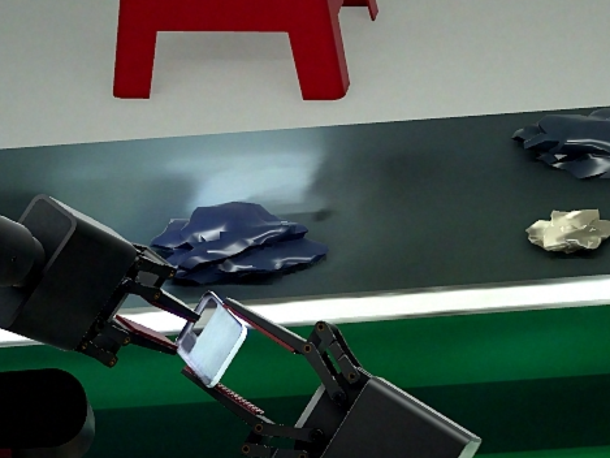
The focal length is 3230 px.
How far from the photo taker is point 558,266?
3341 mm

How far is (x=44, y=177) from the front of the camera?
3.617 m

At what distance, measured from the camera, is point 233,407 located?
252.5cm

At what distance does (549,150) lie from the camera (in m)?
3.552

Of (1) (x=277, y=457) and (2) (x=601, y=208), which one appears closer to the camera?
(1) (x=277, y=457)

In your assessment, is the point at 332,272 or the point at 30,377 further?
the point at 332,272

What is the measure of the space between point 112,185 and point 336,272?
346mm

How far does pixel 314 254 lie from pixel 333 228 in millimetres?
80

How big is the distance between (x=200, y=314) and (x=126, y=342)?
0.180 meters

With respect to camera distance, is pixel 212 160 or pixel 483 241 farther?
pixel 212 160

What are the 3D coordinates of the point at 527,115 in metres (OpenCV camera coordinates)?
(0.253, -0.130, 3.675)

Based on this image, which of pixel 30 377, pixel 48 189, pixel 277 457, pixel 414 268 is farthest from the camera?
pixel 48 189

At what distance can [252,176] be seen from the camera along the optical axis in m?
3.582

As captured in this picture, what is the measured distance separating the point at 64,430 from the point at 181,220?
5.817ft

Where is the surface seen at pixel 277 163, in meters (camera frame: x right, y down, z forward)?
(-0.030, -0.073, 3.608)

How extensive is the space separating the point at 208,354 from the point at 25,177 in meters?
1.126

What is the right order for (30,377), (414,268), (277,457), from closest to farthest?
(30,377), (277,457), (414,268)

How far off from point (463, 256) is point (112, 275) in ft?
3.492

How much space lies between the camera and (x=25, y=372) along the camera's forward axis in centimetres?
168.6

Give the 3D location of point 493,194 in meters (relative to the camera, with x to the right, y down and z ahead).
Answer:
(0.204, -0.037, 3.500)

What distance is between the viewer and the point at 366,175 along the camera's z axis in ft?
11.697

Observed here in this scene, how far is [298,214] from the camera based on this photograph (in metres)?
3.491

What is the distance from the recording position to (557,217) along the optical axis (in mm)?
3394
